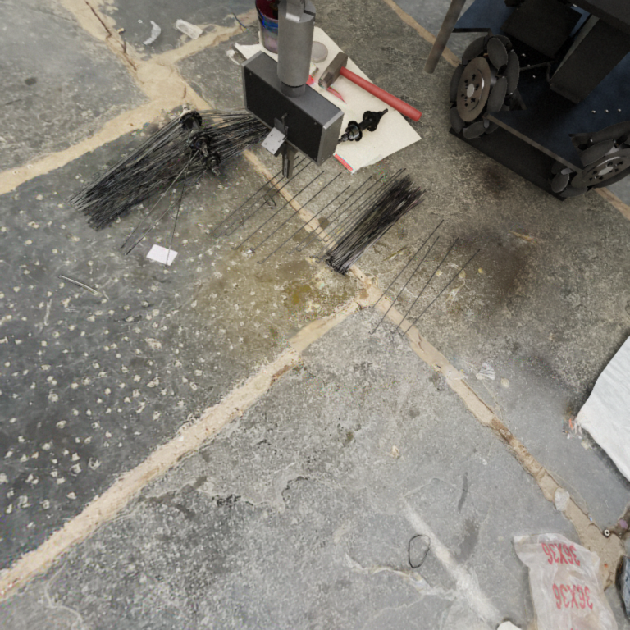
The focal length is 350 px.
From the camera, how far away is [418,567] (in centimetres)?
53.1

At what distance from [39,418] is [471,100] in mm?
962

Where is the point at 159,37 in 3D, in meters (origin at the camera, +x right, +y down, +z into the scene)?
(-0.352, -0.629, 0.793)

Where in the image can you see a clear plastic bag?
[553, 564]

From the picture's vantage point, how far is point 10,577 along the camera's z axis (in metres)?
0.474

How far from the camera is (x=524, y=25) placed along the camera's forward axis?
672 mm

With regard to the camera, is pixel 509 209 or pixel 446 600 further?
pixel 509 209

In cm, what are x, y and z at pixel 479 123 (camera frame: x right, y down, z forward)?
(32.7, -38.1, 69.6)

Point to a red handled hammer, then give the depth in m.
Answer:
(326, 82), 0.770 m

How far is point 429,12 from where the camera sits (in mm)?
922

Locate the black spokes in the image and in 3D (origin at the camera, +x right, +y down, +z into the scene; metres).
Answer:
(212, 162), at (-0.198, -0.293, 0.675)

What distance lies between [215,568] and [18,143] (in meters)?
0.832

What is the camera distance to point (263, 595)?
49.9 centimetres

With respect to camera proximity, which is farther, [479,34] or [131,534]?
[479,34]

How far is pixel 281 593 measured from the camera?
502 mm

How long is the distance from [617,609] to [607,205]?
77.0 cm

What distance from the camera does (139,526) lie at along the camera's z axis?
1.665 ft

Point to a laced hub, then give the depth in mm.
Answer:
[189,122], 648 mm

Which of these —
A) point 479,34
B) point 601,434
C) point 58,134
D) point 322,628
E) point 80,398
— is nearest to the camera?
point 322,628

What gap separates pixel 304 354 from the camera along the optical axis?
61.0cm

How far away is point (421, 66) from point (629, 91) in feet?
1.415
